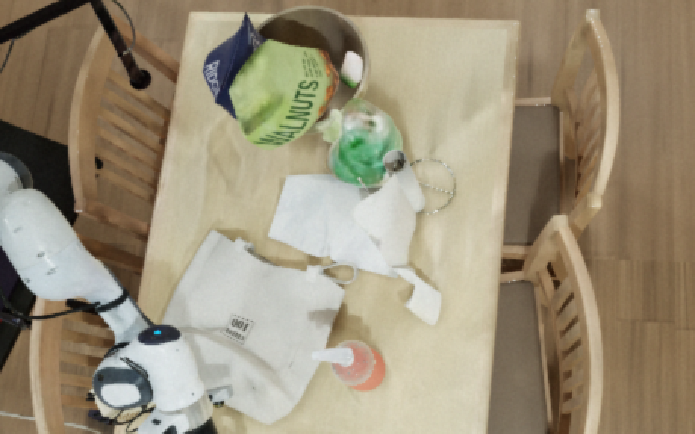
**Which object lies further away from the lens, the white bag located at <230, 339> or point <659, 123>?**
point <659, 123>

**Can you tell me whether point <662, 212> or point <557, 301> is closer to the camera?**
point <557, 301>

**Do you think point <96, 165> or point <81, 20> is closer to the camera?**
point <96, 165>

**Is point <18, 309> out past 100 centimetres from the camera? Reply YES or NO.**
YES

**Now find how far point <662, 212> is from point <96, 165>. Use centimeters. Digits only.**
151

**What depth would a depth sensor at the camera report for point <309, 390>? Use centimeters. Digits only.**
190

